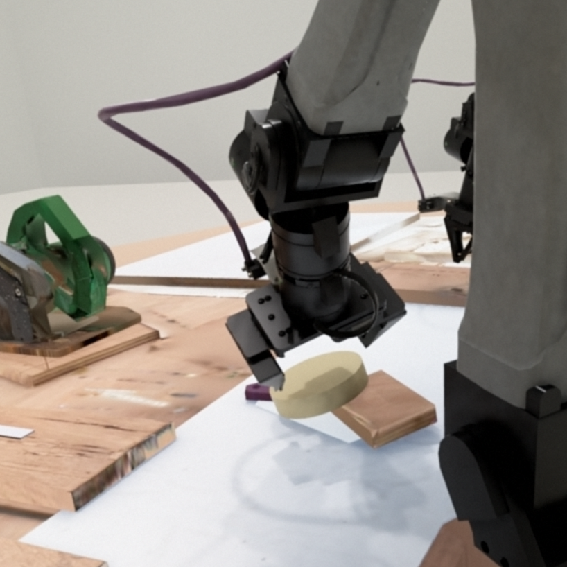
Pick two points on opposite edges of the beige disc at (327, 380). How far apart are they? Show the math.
Physical size ≈ 9.7 cm
Edges: (273, 403), (365, 366)
Size in the image = √((365 − 273)² + (403 − 366)²) = 99 px
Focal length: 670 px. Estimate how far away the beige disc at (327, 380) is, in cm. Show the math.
Distance from the camera = focal length × physical size ÷ size in the image = 670 × 9.7 ÷ 99 = 65.6 cm
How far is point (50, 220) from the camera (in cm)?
92.4
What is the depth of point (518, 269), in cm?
26.2
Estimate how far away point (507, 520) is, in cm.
27.5
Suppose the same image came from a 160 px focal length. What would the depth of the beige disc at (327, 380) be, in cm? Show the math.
Distance from the camera = focal length × physical size ÷ size in the image = 160 × 9.7 ÷ 99 = 15.7 cm
